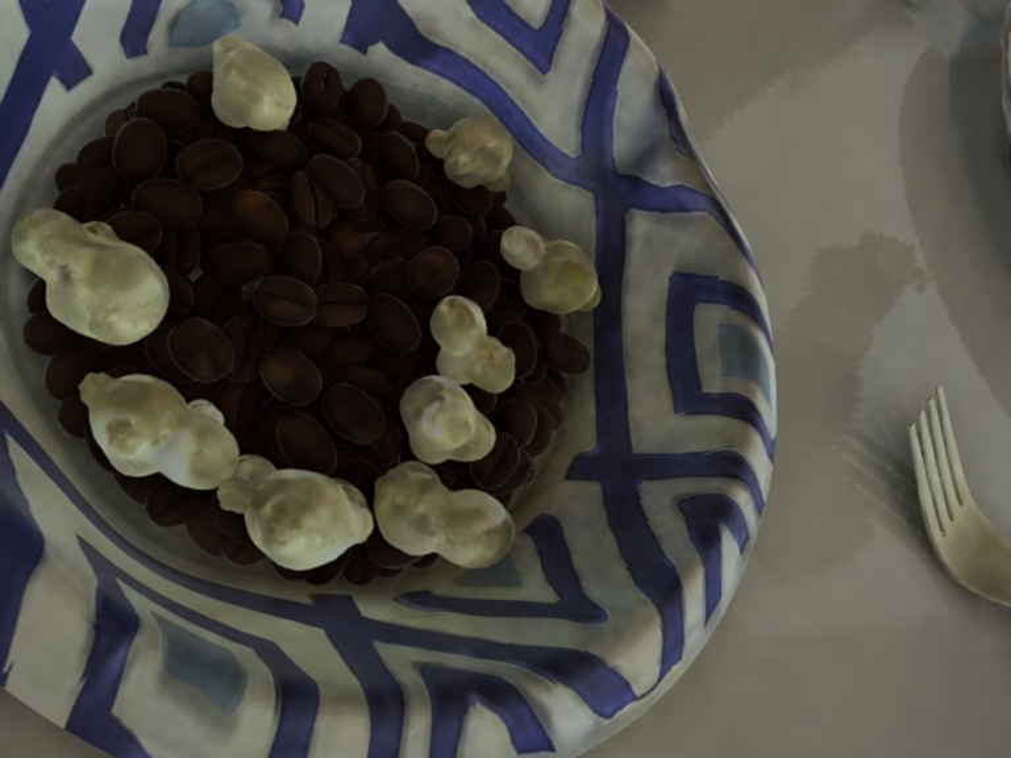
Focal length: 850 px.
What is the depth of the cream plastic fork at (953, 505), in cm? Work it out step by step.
Physical size ≈ 4.8 cm
Edge pixels: (918, 424), (994, 601)
Apparent size = √((994 − 918)² + (601 − 424)²) = 193 px
Distance = focal length × physical size / apparent size = 850 × 4.8 / 193 = 21.1 cm
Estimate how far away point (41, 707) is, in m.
0.09
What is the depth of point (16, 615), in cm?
8.4
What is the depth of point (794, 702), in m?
0.17
